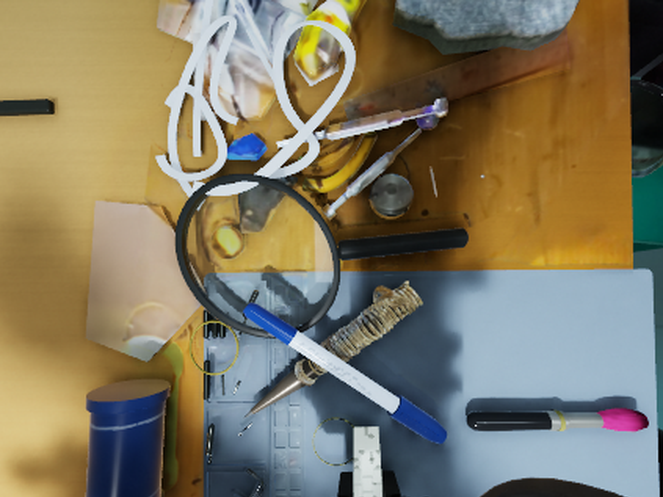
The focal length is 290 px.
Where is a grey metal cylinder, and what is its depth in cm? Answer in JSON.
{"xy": [394, 187], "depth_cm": 17.9}
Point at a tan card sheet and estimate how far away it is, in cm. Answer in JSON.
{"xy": [137, 272], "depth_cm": 18.4}
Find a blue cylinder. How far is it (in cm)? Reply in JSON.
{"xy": [124, 441], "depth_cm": 15.1}
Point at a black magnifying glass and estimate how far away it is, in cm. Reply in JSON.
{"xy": [234, 270], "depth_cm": 17.0}
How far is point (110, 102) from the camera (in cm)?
19.0
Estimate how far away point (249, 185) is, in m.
0.165
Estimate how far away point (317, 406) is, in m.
0.182
